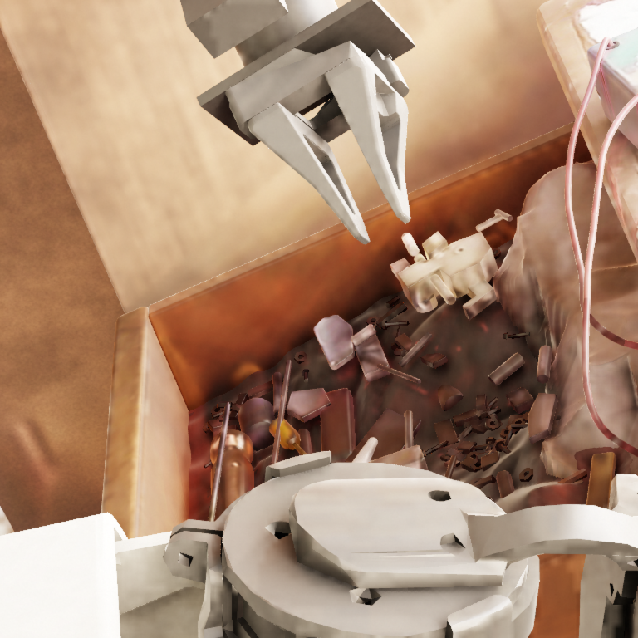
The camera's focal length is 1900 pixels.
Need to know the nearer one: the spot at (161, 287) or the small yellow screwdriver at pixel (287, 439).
small yellow screwdriver at pixel (287, 439)
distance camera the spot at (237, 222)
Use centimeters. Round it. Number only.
132
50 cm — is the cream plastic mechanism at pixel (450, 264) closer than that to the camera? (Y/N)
N
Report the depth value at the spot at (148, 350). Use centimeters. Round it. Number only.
119
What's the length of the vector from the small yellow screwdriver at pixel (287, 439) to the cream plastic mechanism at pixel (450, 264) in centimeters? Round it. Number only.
14
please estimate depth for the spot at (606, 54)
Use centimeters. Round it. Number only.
100
